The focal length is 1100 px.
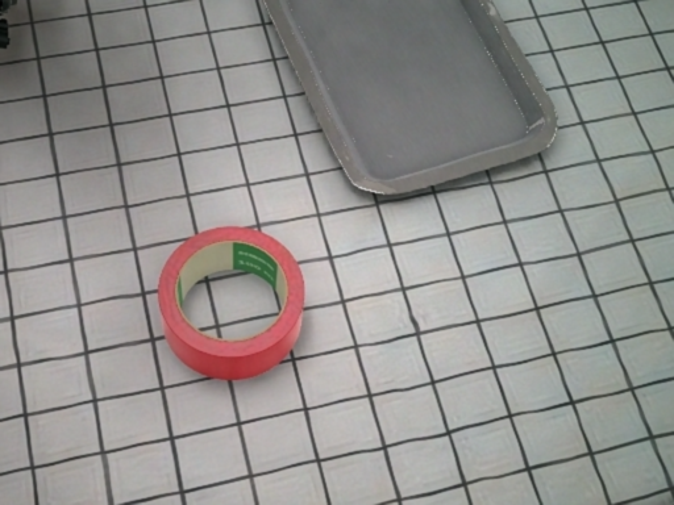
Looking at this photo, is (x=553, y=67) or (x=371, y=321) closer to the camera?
(x=371, y=321)

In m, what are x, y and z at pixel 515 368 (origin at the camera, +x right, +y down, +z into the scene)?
(0.131, 0.085, 0.808)

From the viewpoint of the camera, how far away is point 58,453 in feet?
2.465

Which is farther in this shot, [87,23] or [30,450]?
[87,23]

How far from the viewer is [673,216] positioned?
2.894 ft

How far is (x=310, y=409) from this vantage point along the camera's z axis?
781 millimetres

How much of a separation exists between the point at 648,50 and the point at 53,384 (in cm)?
57.4

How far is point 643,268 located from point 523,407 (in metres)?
0.156

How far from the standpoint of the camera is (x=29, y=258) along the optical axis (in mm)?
819

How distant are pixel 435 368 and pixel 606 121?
0.275 m

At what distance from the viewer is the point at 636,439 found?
790mm

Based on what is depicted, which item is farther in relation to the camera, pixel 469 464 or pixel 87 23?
pixel 87 23

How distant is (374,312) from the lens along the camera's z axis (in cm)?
82.1

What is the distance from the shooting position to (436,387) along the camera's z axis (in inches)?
31.35

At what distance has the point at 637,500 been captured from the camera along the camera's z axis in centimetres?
76.9

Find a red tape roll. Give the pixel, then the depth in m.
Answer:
[188,267], 0.788 m

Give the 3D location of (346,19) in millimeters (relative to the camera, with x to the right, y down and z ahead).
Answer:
(8, -201, 947)

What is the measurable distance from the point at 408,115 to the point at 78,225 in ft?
0.919
